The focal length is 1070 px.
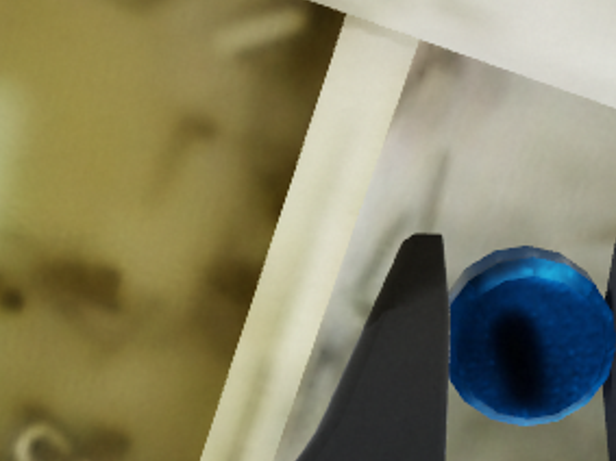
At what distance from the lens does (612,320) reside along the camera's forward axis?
0.091 m

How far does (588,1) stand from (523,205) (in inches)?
1.60

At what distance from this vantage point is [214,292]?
10.5 centimetres

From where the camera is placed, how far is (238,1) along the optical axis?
9.7 cm

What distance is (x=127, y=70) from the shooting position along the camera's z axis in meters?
0.099

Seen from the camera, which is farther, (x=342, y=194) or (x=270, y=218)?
(x=270, y=218)

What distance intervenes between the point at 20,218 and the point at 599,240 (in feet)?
0.181

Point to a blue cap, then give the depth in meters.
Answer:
(560, 333), 0.091 meters

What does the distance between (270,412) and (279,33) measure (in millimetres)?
39

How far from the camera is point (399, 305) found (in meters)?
0.078

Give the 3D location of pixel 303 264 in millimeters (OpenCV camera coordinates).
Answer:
(0, 2, 70)

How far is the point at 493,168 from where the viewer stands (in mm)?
99

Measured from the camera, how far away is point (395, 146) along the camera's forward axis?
0.099 metres

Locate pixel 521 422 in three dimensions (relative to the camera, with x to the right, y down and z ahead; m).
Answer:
(0.019, 0.017, 0.093)

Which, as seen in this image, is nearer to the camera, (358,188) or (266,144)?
(358,188)

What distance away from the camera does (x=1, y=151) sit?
0.336ft
